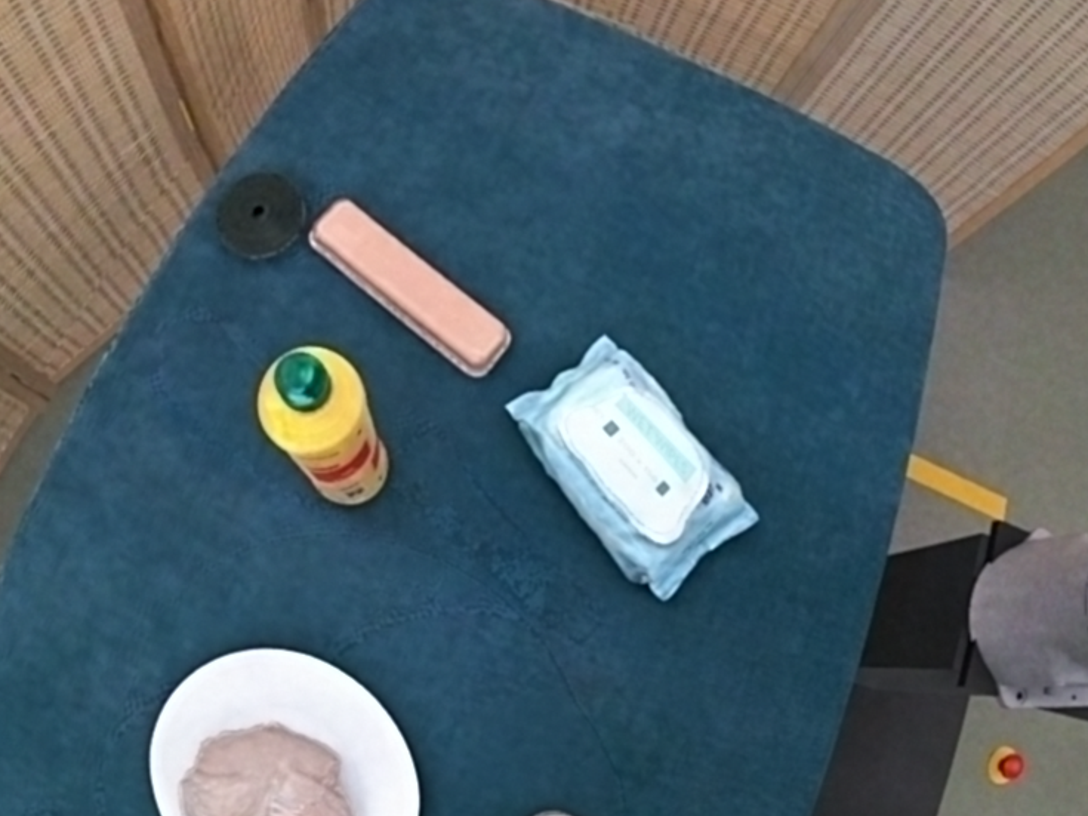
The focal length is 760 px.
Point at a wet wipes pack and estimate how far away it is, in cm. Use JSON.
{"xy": [615, 483], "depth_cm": 54.0}
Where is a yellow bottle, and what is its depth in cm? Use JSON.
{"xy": [347, 461], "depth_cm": 42.7}
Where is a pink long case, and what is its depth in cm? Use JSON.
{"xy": [363, 242], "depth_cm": 60.0}
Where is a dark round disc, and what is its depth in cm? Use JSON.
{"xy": [243, 230], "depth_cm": 58.2}
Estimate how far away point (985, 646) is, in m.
0.62
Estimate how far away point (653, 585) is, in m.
0.56
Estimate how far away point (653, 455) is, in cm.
55.5
